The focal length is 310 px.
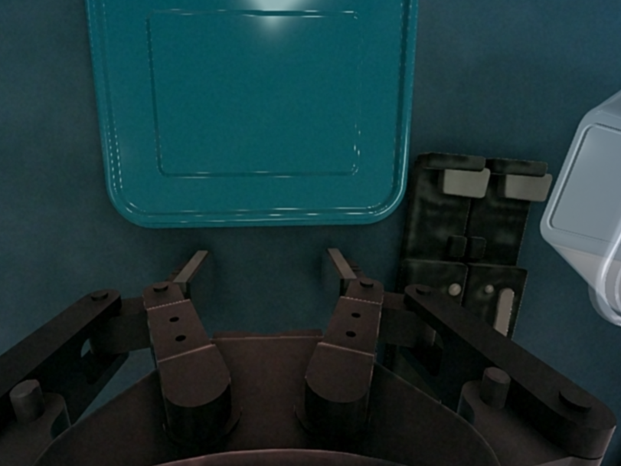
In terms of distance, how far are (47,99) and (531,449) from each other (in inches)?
7.87

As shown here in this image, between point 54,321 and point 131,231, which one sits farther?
point 131,231

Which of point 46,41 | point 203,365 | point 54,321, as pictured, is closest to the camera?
point 203,365

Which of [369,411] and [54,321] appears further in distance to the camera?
[54,321]

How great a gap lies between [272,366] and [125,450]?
0.107 ft

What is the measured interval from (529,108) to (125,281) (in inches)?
8.55

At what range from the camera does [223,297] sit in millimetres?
156

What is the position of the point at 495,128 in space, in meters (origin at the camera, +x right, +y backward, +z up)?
(0.089, -0.161, 0.051)

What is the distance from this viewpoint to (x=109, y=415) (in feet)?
0.187

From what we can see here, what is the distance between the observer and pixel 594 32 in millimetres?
159

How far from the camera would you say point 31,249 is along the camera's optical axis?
0.449 ft

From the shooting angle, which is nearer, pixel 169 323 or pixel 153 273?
pixel 169 323

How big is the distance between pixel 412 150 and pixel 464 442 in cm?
12.7

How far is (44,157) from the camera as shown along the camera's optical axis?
130 mm

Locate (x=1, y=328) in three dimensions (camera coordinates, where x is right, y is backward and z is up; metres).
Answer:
(-0.158, -0.142, -0.049)

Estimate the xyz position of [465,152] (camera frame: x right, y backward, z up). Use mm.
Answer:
(75, -161, 40)

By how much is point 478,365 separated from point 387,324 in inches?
1.29

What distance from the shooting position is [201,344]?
0.070 meters

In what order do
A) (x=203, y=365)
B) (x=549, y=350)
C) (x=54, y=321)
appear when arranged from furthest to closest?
1. (x=549, y=350)
2. (x=54, y=321)
3. (x=203, y=365)

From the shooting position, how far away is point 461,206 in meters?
0.158

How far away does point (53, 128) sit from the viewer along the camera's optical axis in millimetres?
128

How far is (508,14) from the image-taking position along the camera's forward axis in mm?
150

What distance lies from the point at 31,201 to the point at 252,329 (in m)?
0.124
